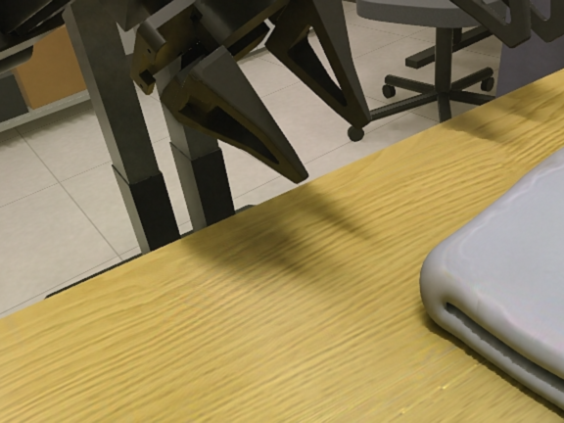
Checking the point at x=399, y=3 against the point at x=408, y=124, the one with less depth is the point at x=399, y=3.
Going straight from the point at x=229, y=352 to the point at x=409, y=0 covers 5 ft.
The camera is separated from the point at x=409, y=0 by 6 ft.
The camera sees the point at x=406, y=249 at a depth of 1 ft.
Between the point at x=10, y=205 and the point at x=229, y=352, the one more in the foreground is the point at x=229, y=352.
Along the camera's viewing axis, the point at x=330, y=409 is 1 ft out.
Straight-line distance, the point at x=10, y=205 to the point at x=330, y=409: 7 ft.
